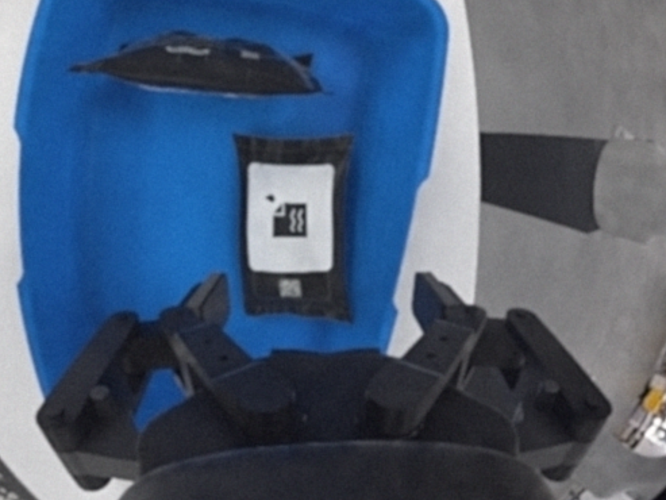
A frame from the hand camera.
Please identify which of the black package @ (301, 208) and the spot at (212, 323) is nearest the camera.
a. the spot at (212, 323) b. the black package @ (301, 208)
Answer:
a
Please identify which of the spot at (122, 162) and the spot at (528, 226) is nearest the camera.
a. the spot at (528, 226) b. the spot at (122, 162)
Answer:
b
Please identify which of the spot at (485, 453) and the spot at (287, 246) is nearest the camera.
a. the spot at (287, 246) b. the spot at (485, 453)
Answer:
b
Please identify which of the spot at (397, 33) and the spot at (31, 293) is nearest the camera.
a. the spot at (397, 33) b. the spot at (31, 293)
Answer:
b
